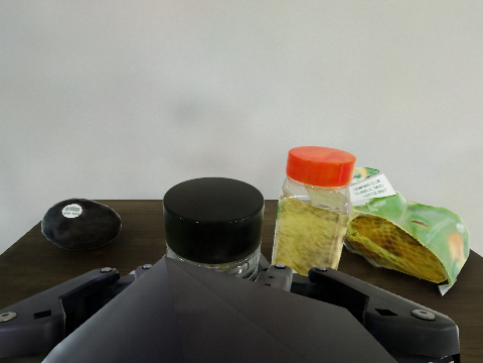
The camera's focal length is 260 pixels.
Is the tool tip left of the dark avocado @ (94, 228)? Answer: Nope.
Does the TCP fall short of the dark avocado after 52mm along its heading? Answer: Yep.
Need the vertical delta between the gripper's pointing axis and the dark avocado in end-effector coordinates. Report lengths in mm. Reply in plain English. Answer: The dark avocado is 9mm up.
